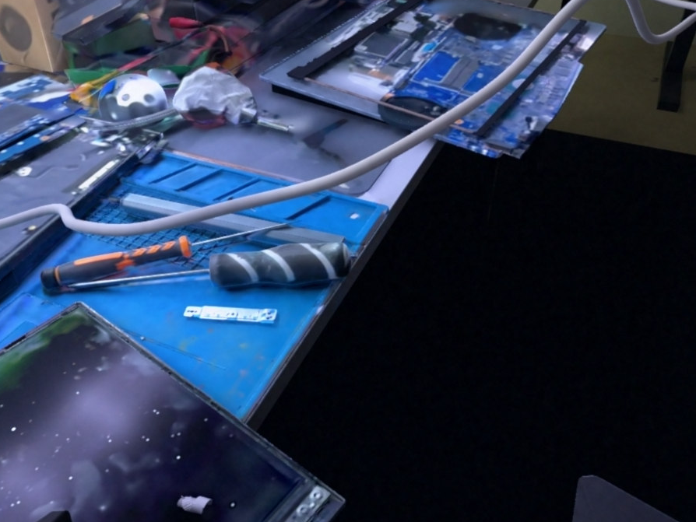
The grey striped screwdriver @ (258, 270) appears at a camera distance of 38 centimetres.
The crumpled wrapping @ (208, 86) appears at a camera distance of 56 centimetres.
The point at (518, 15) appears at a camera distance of 74 centimetres.
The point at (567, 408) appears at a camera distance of 124 centimetres.
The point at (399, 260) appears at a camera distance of 161 centimetres.
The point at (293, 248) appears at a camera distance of 39 centimetres.
